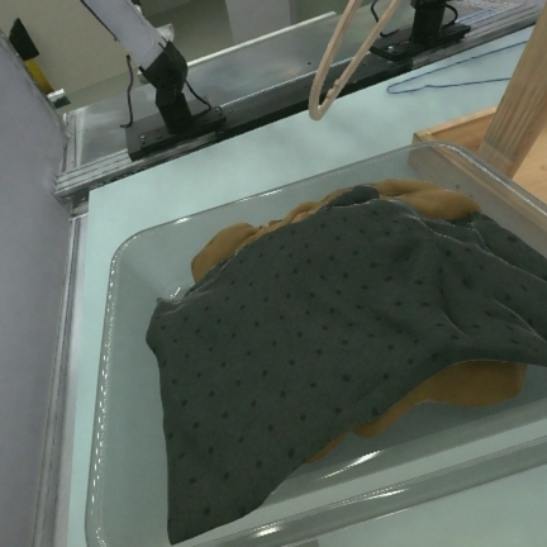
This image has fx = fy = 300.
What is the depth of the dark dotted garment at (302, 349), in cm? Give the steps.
Physical span ~ 35.4 cm
Opposite edges: (162, 407), (540, 253)
Span in pixels = sqrt((540 - 162)**2 + (407 - 253)**2) = 408 px
Depth = focal length * physical span / span in pixels = 300 * 35.4 / 408 = 26.0 cm
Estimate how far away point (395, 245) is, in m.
0.264
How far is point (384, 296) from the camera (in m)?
0.251
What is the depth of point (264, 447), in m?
0.203
